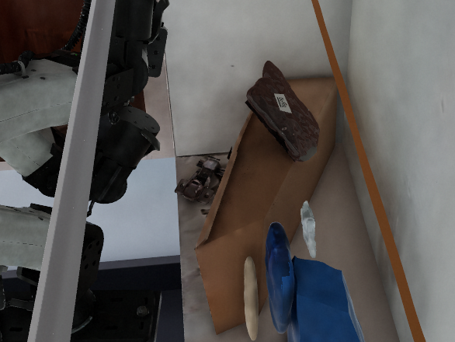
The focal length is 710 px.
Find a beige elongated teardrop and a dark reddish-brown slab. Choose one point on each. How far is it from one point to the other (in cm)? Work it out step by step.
Beige elongated teardrop: at (249, 289), depth ≈ 84.2 cm
Dark reddish-brown slab: at (271, 98), depth ≈ 96.3 cm
Offset across the image ≈ 22.7 cm
Depth offset = 96.3 - 84.2 = 12.1 cm
Straight-line distance = √(offset across the image² + depth offset²) = √(22.7² + 12.1²) = 25.7 cm
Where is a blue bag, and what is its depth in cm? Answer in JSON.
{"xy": [319, 305], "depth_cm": 74.0}
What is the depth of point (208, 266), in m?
0.842
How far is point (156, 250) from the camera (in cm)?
174.6
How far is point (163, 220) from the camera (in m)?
1.689
